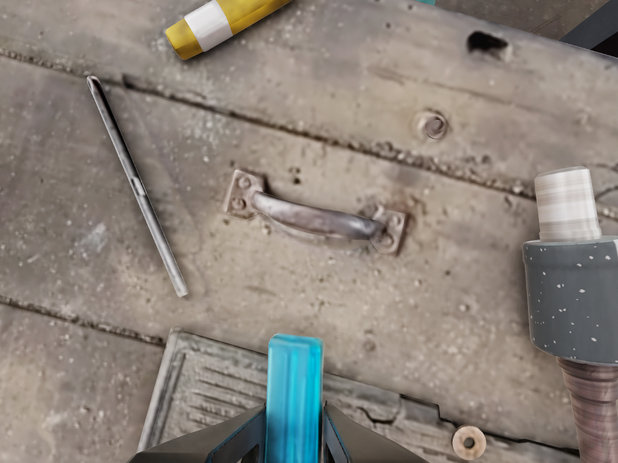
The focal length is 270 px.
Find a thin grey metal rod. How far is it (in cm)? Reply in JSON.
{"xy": [152, 217], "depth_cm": 15.1}
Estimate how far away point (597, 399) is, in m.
0.13
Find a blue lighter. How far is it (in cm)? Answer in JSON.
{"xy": [290, 428], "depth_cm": 11.3}
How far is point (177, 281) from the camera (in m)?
0.15
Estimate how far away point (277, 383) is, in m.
0.12
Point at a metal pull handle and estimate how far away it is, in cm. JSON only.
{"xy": [381, 236], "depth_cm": 15.1}
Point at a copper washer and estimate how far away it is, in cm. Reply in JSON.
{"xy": [474, 431], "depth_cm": 14.9}
